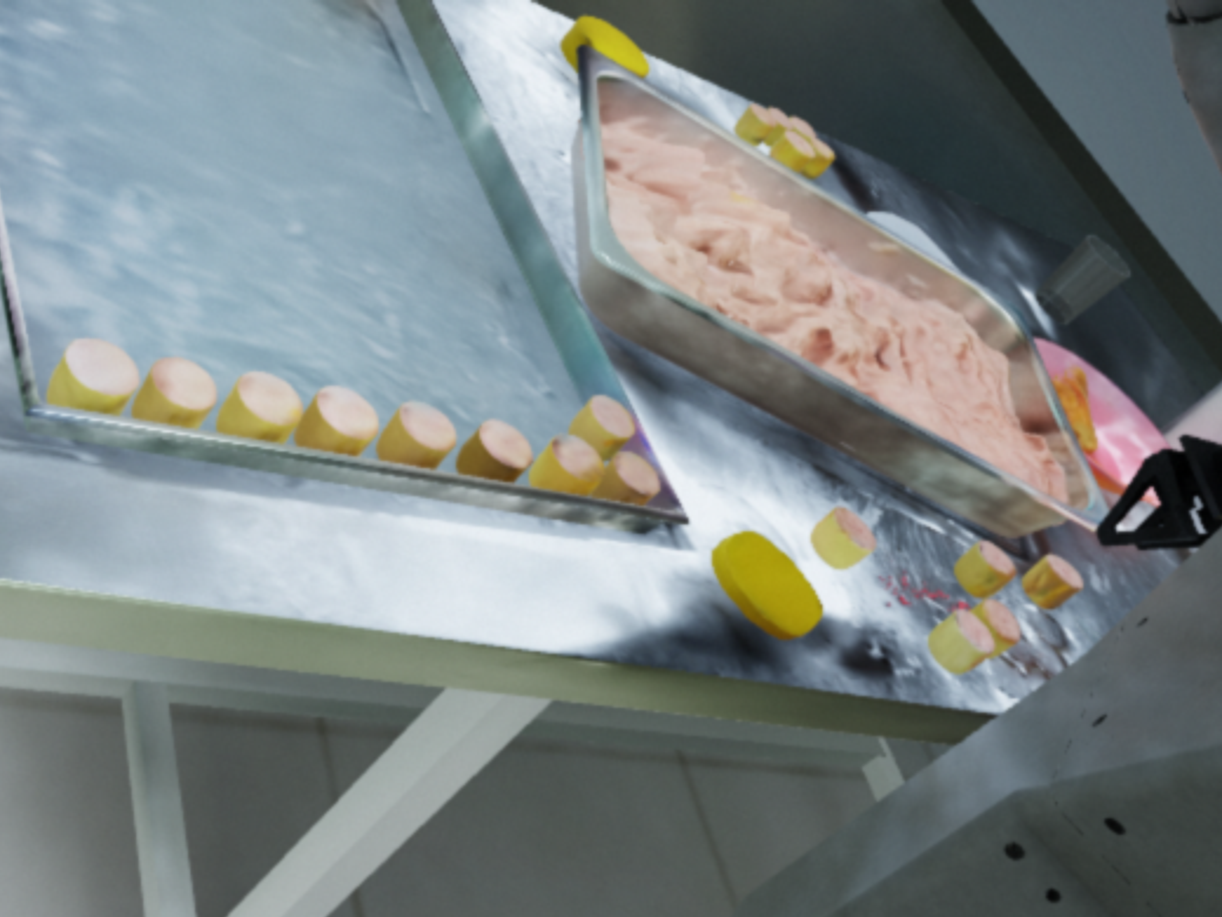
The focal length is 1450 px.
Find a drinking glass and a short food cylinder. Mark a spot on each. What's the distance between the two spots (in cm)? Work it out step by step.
Drinking glass: pixel (1086, 266), depth ≈ 164.1 cm
Short food cylinder: pixel (1049, 584), depth ≈ 117.1 cm
Gap across the image ≈ 39.2 cm
Depth gap = 164.1 − 117.1 = 47.0 cm
Distance = √(gap across the image² + depth gap²) = √(39.2² + 47.0²) = 61.2 cm
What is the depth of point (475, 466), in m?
0.85
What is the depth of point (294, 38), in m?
1.11
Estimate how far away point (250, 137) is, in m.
0.98
